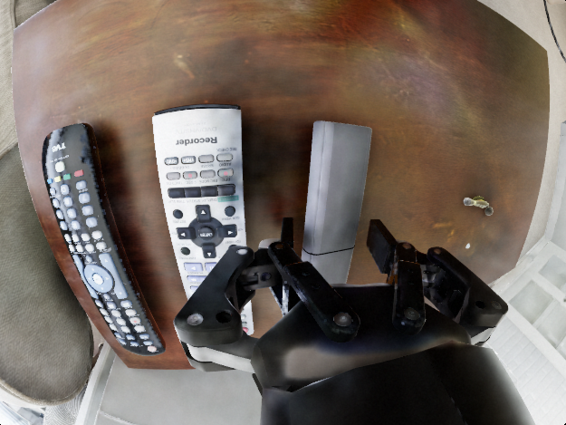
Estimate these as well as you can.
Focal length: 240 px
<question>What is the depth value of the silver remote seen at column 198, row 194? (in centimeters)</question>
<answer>About 13.5 centimeters</answer>
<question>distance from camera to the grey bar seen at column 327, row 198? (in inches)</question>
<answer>About 5.7 inches</answer>
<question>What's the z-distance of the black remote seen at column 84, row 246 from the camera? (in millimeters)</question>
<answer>About 128 millimeters</answer>
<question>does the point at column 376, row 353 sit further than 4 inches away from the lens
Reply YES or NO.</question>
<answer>NO</answer>
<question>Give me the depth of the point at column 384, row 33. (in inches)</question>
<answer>About 5.3 inches</answer>
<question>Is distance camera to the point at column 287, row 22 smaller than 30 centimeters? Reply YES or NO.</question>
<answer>YES</answer>
